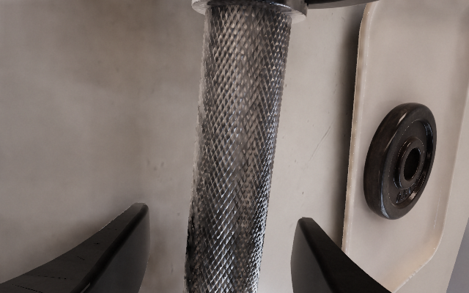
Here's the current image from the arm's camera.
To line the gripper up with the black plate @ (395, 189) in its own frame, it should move 13 cm right and 5 cm down.
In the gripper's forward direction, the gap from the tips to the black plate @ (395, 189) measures 13 cm.
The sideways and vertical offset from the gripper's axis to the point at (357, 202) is 9 cm right and 6 cm down.
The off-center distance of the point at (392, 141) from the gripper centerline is 11 cm right.
